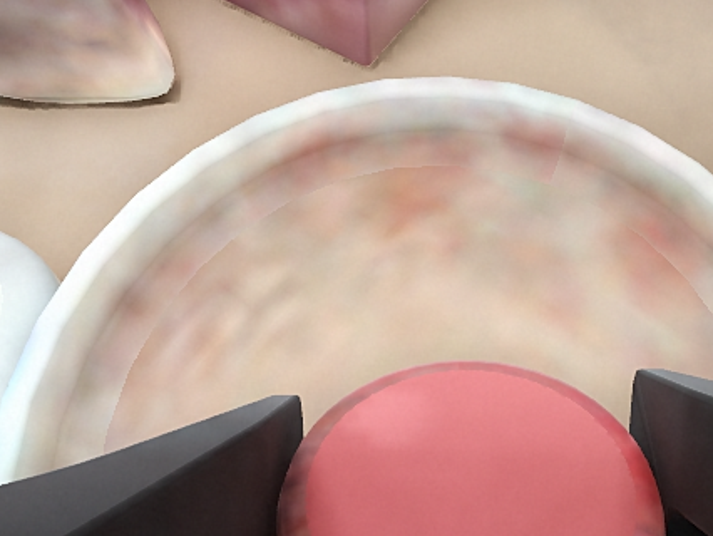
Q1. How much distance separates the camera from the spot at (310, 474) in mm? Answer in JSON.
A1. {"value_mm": 71}

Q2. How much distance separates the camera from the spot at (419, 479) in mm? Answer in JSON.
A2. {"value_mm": 70}

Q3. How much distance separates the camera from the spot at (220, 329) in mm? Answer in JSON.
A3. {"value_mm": 109}

